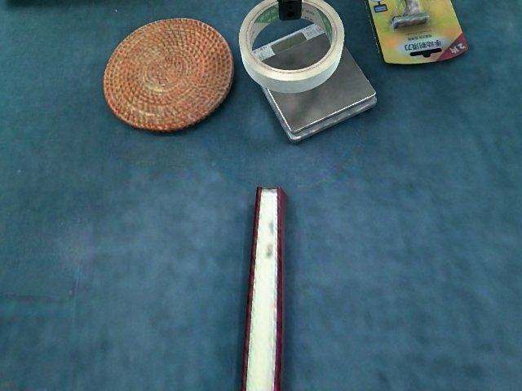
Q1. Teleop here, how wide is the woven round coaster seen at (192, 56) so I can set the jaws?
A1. 160 mm

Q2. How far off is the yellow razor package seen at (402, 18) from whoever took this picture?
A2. 389 mm

